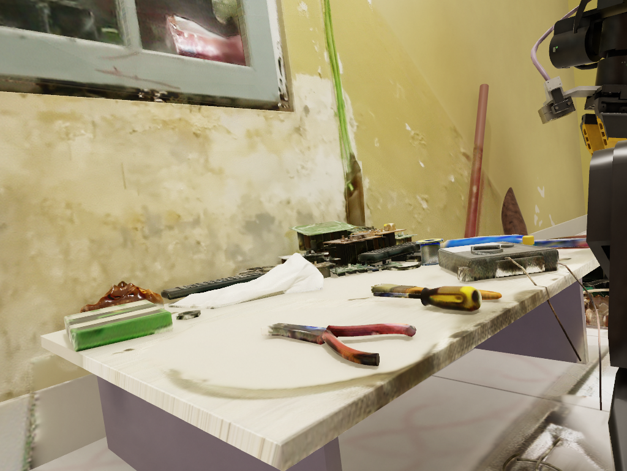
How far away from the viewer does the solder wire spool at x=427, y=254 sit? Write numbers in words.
Thirty-four inches
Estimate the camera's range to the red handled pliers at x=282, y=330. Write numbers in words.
Nineteen inches
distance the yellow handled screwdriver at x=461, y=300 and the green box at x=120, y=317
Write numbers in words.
Seventeen inches
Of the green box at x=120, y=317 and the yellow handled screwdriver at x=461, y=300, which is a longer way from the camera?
The green box
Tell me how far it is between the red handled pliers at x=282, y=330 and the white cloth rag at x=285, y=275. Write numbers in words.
Twelve inches
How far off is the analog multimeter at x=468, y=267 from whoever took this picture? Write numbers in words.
Twenty-six inches
